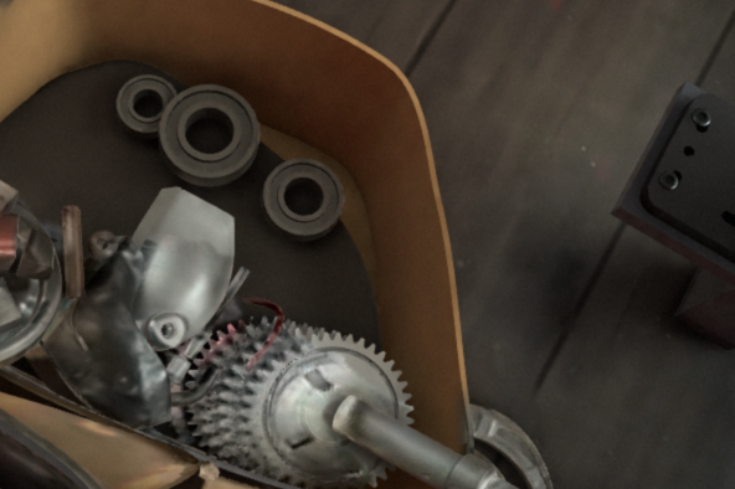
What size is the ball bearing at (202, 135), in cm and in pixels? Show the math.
Actual size ~ 5.5 cm
Endpoints: (157, 135), (259, 135)
Size in pixels = 259 - 157 = 102 px
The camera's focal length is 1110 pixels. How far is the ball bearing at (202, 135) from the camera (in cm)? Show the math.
Depth = focal length * actual size / size in pixels = 1110 * 5.5 / 102 = 59.9 cm
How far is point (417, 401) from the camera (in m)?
0.594
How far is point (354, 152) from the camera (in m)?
0.656
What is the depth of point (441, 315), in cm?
57.0
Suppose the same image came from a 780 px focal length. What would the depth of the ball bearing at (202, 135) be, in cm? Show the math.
Depth = focal length * actual size / size in pixels = 780 * 5.5 / 102 = 42.1 cm
